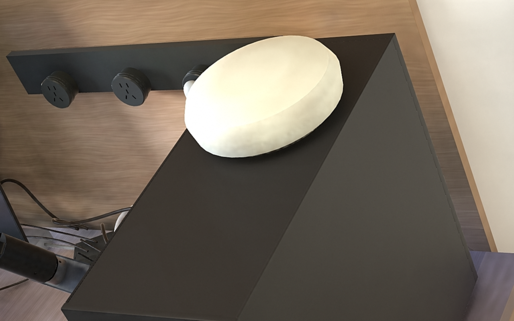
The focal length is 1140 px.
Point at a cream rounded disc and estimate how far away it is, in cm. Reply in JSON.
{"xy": [230, 116], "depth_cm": 119.8}
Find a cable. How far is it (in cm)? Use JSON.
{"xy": [101, 216], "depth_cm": 185.5}
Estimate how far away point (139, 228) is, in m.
1.197
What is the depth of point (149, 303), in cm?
109.2
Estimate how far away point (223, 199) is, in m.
1.184
